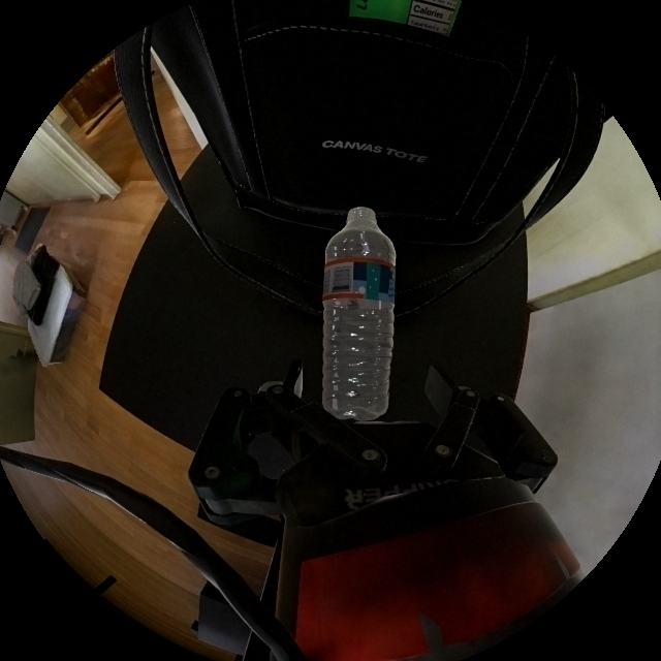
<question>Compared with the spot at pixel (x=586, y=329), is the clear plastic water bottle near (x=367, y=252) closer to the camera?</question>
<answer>Yes.</answer>
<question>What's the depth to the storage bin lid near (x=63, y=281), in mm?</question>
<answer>586 mm, roughly.</answer>
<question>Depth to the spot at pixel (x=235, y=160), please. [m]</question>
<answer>It's roughly 0.21 m from the lens.</answer>
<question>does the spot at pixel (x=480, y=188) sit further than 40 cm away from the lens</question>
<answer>No.</answer>
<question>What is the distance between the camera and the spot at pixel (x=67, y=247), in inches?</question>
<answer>29 in or so.</answer>
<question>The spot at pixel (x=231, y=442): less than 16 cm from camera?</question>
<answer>Yes.</answer>
